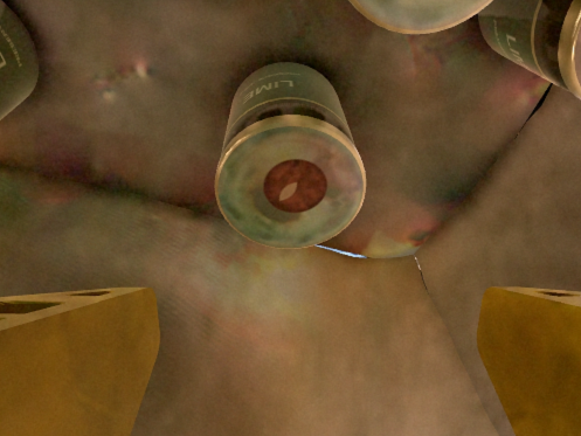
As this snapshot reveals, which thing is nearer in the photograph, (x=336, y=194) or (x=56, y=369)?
(x=56, y=369)

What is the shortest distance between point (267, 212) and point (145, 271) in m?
0.072

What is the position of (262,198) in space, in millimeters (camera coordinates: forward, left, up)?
(130, 9, 6)

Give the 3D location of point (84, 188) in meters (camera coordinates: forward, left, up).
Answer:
(0.192, 0.098, 0.014)

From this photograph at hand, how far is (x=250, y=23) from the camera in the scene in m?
0.157

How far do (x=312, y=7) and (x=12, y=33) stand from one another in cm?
10.8

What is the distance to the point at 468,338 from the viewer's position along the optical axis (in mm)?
168

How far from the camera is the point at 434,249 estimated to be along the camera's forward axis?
216 millimetres

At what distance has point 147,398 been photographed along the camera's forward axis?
13.6cm

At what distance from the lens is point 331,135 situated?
0.117 metres

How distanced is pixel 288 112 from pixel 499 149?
0.406 ft

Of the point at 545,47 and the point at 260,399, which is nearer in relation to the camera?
the point at 545,47

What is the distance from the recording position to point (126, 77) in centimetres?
16.6

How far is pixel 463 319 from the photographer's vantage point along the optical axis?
0.175 metres

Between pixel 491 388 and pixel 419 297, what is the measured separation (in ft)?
0.199

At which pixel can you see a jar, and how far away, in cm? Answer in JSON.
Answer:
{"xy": [302, 182], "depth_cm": 12.7}

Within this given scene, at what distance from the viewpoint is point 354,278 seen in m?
0.216

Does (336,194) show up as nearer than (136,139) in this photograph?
Yes
